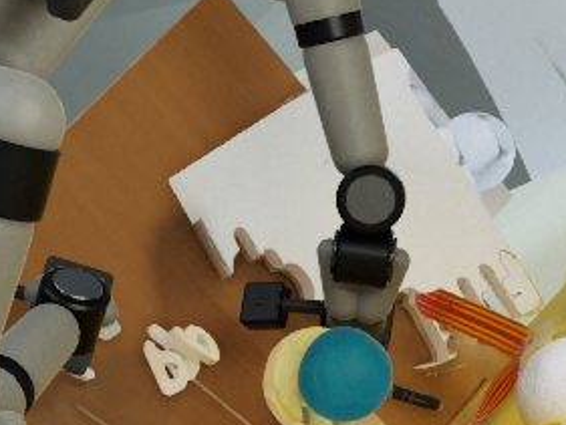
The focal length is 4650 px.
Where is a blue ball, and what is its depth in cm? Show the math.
Pixel: (343, 383)
Opposite edges: (324, 417), (366, 333)
Apparent size = sqrt((366 - 324)^2 + (417 - 333)^2) = 94 px
Physical size: about 8.3 cm
Distance = focal length * physical size / apparent size = 4650 * 8.3 / 94 = 410.6 cm
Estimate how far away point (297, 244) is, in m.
4.547
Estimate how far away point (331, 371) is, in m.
4.098
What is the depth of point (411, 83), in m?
4.654
